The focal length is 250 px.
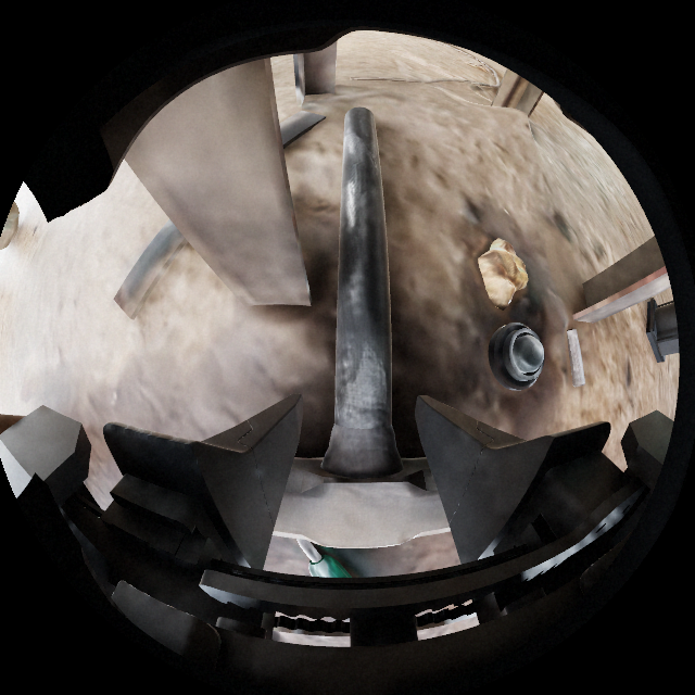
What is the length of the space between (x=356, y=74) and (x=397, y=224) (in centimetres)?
28.8

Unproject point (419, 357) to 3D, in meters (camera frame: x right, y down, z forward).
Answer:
(0.041, 0.006, 0.138)

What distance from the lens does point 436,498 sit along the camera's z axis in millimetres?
90

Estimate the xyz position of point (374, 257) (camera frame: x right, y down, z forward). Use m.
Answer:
(0.013, -0.043, 0.115)

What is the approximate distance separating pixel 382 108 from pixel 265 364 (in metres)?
0.268

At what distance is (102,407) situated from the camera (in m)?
0.123

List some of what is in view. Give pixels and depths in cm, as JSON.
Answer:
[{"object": "short grey rod", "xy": [577, 377], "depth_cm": 13.1}, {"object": "flat steel bar", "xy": [158, 258], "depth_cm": 13.6}, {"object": "hammer", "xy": [386, 488], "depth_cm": 9.0}]

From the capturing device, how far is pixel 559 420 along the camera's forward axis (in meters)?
0.134

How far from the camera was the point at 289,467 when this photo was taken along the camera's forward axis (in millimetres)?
85

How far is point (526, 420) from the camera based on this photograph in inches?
5.13

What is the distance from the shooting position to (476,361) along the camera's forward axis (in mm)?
135

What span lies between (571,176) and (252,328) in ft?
1.421

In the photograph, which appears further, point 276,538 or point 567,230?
point 567,230

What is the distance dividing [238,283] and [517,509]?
12.9cm

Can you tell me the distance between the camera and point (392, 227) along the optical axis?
15.1 centimetres

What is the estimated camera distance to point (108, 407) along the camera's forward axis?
0.123 m

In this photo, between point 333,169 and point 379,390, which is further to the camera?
point 333,169

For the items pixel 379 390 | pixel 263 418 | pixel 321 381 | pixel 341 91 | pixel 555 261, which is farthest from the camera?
pixel 341 91
